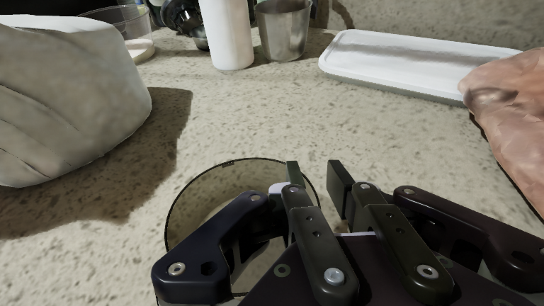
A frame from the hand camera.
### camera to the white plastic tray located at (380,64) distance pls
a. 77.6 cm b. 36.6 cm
b.

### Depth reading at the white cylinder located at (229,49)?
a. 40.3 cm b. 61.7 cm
a.

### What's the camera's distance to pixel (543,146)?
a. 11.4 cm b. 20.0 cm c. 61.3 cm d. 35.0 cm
b.

